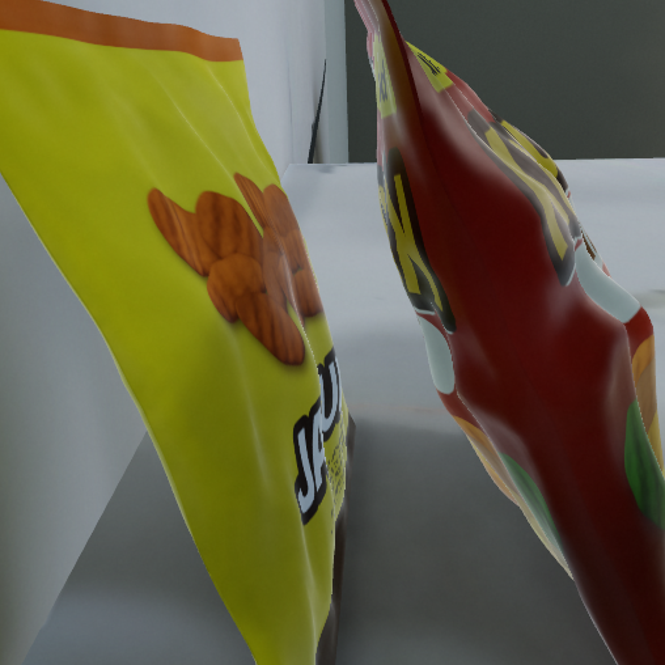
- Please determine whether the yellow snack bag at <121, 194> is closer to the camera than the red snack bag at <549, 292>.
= No
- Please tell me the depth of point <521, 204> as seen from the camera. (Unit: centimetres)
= 10.3
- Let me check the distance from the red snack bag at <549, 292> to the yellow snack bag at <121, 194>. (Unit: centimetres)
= 7.0
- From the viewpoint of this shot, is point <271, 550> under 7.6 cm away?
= No
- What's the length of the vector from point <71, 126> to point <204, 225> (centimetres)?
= 3.3
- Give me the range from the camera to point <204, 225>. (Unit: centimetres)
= 15.1
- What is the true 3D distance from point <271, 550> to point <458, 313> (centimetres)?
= 6.2
